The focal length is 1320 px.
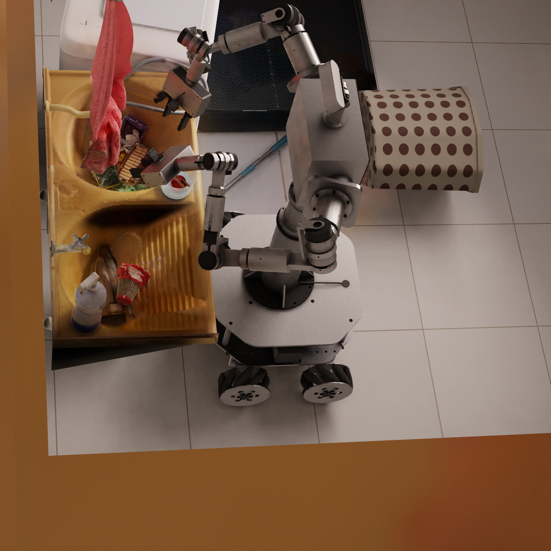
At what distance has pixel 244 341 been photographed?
4.474 m

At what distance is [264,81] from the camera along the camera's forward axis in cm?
535.2

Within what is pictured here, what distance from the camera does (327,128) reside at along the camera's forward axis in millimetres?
3774

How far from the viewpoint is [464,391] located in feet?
16.022

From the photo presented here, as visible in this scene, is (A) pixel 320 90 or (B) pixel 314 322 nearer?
(A) pixel 320 90

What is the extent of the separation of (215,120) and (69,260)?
140.5 cm

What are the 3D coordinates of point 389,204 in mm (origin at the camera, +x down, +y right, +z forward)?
(-281, 454, 5238)

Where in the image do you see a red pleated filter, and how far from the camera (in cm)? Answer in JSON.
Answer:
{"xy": [129, 283], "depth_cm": 393.0}

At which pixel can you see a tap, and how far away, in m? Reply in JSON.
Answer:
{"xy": [55, 249], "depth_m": 3.749}

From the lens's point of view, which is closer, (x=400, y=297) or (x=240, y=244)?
(x=240, y=244)

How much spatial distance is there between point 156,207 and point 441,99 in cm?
147.9

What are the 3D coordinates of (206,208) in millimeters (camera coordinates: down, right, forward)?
(-187, -192, 3657)

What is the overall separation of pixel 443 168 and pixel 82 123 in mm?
1424

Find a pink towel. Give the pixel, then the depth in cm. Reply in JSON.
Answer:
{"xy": [104, 123], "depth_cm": 370.0}

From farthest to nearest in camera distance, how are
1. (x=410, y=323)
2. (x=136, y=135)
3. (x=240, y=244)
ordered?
(x=410, y=323) → (x=240, y=244) → (x=136, y=135)

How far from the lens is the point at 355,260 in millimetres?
4701

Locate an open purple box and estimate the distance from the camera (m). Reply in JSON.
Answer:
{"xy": [127, 125], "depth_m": 4.332}

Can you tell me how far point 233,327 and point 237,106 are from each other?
1.136 meters

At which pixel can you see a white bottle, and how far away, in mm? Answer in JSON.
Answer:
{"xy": [88, 301], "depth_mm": 3631}

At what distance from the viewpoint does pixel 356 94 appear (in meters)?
3.850

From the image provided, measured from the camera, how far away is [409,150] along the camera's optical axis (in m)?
4.922

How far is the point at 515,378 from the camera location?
194.69 inches
